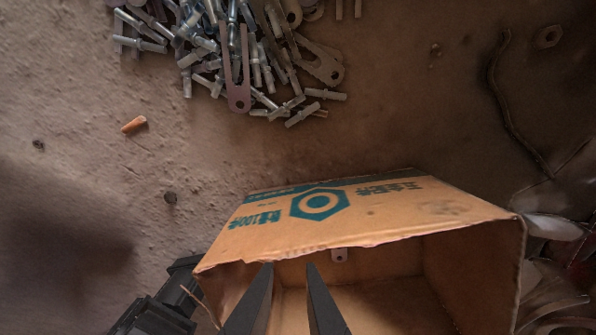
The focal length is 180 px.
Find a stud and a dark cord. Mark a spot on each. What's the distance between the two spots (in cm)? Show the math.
Stud: at (315, 93), depth: about 20.9 cm
Dark cord: at (490, 80), depth: about 19.7 cm
Gap in the image plane: about 19.6 cm
Depth gap = 20.9 - 19.7 = 1.2 cm
Total distance = sqrt(gap in the image plane^2 + depth gap^2) = sqrt(19.6^2 + 1.2^2) = 19.6 cm
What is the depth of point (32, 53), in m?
0.218
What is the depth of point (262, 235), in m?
0.162
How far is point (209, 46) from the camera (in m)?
0.179
